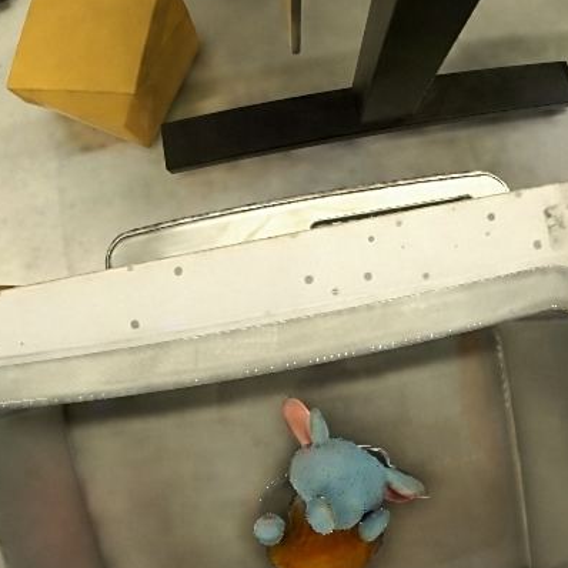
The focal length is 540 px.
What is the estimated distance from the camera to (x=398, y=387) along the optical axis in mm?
233

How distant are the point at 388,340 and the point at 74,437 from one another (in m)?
0.160

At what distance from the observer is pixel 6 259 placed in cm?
75.5

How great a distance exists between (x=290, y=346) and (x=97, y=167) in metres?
0.672

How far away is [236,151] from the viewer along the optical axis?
2.229ft

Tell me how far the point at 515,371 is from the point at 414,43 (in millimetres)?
342

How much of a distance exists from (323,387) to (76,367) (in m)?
0.108

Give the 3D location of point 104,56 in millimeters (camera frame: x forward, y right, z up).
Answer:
(571, -214, 260)

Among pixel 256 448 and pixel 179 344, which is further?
pixel 256 448

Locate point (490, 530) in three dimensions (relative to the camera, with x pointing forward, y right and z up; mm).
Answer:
(230, 96, -121)

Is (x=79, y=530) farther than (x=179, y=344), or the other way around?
(x=79, y=530)

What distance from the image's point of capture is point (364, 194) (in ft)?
0.983

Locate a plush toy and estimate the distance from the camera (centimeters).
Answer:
(314, 543), 20.8 centimeters

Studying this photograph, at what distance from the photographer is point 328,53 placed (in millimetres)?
741

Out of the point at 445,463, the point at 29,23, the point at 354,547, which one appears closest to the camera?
the point at 354,547

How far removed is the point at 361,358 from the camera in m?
0.233

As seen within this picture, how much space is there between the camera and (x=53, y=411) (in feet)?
0.754

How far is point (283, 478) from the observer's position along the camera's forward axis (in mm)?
235
